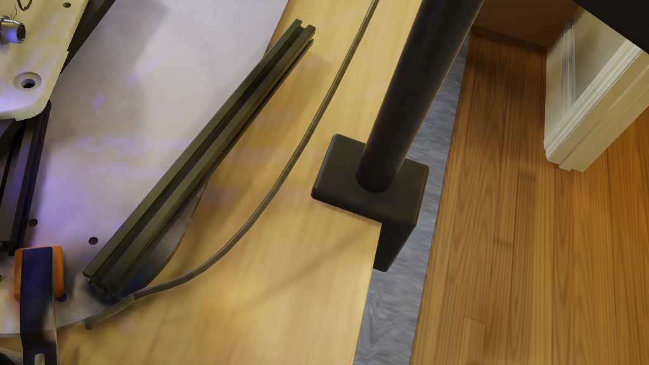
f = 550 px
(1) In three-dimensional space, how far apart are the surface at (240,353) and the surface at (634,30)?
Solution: Approx. 26.5 cm.
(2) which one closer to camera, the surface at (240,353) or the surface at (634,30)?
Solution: The surface at (634,30).
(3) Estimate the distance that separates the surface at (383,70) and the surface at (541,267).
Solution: Approx. 99.8 cm.
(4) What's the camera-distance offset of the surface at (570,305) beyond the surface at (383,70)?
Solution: Approx. 78.4 cm.
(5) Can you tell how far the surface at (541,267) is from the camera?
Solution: Approx. 132.2 cm.
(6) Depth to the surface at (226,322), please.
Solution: Approx. 34.4 cm.
